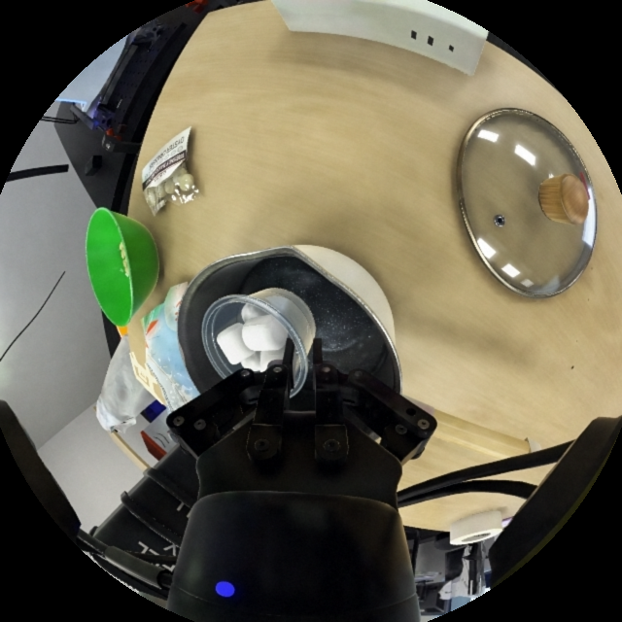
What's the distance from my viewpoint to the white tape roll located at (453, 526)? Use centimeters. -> 29.0 centimeters
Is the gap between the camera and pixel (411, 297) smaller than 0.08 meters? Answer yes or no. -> no
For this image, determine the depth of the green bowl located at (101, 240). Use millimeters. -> 224 millimeters
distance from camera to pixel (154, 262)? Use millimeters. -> 230 millimeters
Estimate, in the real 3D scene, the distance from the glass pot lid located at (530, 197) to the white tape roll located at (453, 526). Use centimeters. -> 65.0 centimeters
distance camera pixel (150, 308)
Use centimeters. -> 29.7 centimeters
